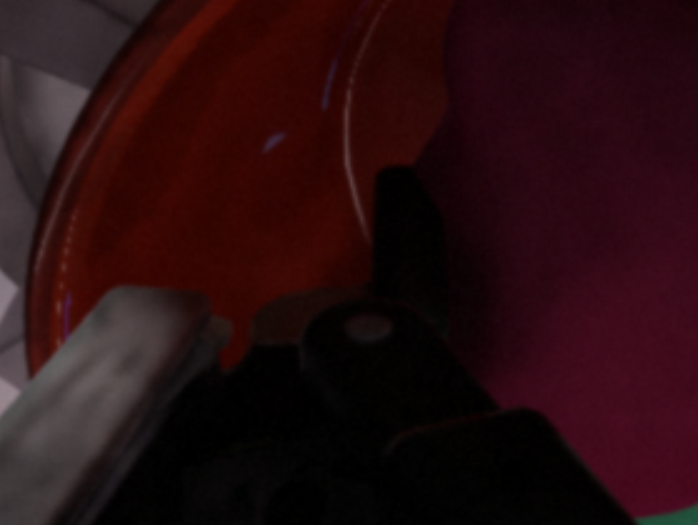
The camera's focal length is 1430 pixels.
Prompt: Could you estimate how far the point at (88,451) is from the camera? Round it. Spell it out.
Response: ten centimetres

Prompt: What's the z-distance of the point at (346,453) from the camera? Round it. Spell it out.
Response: twelve centimetres

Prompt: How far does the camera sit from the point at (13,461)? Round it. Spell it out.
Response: ten centimetres

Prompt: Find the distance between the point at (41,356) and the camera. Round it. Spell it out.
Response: sixteen centimetres

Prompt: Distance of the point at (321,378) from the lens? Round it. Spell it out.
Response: twelve centimetres

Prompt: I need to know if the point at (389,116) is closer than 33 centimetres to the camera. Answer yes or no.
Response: yes

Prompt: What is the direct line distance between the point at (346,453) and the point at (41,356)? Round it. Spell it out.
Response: five centimetres

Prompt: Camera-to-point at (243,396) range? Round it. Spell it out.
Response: thirteen centimetres

